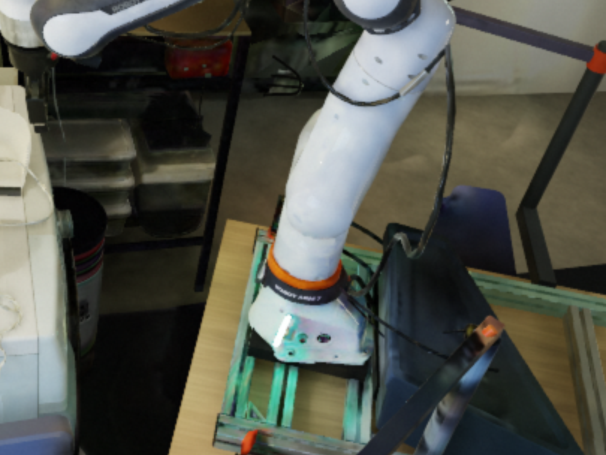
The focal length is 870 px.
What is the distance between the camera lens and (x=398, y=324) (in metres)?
1.406

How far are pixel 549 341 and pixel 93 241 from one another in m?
1.084

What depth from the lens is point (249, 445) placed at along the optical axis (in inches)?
52.38

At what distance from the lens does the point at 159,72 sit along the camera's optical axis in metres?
2.238

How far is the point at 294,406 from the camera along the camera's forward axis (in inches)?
57.64

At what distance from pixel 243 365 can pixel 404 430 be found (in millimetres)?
571

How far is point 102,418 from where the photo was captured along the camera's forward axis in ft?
7.760

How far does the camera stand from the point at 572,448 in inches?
49.99

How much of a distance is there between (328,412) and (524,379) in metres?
0.322

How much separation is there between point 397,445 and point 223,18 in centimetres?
153.8

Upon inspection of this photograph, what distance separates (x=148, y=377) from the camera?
8.233ft

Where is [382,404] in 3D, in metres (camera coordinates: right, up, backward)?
(0.123, -0.279, -1.372)

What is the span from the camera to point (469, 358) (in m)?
1.046

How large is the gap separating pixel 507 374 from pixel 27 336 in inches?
28.85

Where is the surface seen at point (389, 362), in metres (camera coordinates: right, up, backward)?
(0.130, -0.205, -1.325)

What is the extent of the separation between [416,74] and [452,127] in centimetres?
21.7

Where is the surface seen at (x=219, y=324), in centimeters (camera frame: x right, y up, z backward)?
(-15.3, -17.6, -157.2)

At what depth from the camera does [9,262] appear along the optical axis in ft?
4.363
